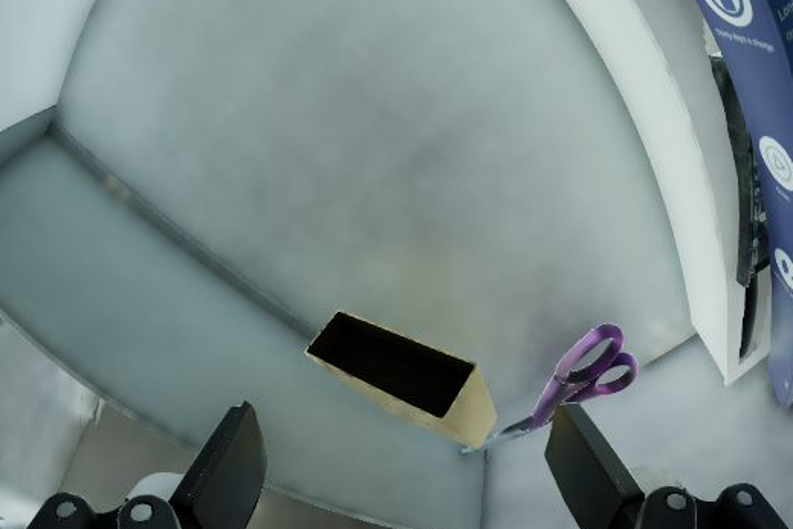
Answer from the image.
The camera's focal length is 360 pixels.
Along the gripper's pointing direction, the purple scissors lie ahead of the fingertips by 5.0 centimetres.
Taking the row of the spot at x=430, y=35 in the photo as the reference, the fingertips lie below it.
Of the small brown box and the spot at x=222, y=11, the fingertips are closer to the small brown box.
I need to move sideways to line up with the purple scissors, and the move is 9.0 centimetres right.
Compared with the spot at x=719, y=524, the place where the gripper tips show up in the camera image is higher.
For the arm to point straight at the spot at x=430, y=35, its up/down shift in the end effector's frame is 11.2 centimetres up.
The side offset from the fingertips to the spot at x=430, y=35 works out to 0.7 centimetres right.
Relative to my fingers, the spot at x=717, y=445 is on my right.
